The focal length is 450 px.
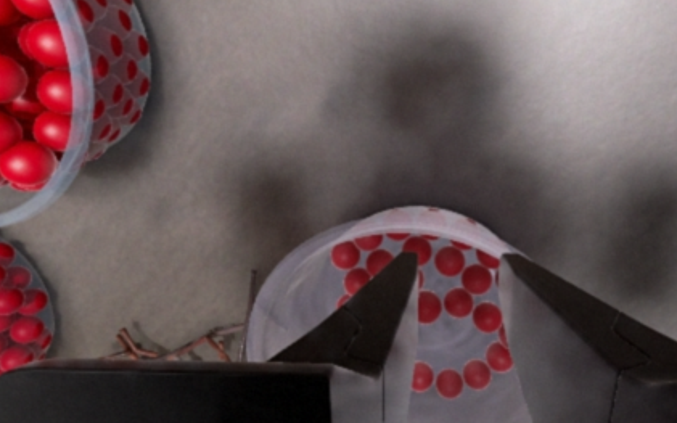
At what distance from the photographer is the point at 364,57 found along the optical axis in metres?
0.169

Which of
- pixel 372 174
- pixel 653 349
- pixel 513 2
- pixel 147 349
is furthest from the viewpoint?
pixel 147 349

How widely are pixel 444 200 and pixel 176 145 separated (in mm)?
120

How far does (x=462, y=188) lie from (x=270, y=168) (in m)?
0.083

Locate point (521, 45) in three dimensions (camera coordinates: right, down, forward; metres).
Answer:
(0.068, -0.061, 0.152)

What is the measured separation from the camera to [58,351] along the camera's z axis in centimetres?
27.6

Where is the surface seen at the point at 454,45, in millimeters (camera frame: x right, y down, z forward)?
(44, -62, 158)

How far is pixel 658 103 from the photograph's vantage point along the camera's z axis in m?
0.146

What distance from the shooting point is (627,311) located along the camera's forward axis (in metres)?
0.179

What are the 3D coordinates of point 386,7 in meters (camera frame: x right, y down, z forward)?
(0.019, -0.076, 0.160)

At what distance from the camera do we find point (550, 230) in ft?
0.575

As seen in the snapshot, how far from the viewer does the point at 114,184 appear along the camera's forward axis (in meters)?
0.223

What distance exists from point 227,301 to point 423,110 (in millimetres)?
135

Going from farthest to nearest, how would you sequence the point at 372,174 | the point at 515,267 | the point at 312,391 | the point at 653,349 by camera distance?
the point at 372,174 > the point at 515,267 > the point at 653,349 > the point at 312,391

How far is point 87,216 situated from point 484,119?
192mm

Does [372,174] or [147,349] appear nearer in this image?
[372,174]

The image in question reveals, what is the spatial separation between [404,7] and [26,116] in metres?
0.132

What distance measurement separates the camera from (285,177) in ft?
0.651

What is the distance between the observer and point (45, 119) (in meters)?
0.152

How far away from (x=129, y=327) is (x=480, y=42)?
223mm

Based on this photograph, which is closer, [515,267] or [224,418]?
[224,418]

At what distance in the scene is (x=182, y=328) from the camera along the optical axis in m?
0.247

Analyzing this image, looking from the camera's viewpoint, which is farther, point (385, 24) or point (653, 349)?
point (385, 24)
